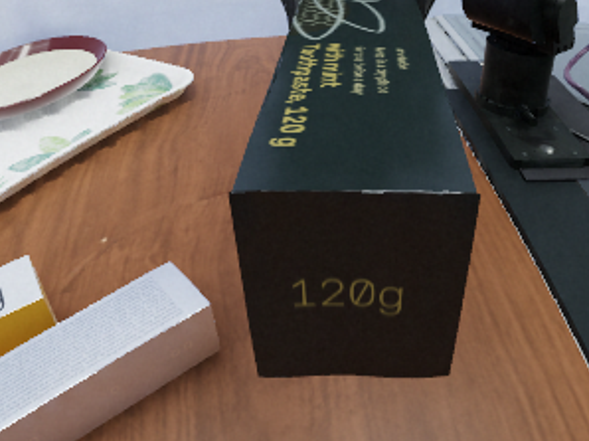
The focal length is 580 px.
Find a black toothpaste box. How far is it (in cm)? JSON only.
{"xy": [342, 252], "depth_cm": 9.5}
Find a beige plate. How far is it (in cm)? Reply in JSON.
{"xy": [38, 76], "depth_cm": 57.3}
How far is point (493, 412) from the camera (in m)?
0.281
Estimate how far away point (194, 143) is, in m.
0.465
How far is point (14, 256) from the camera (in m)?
0.359
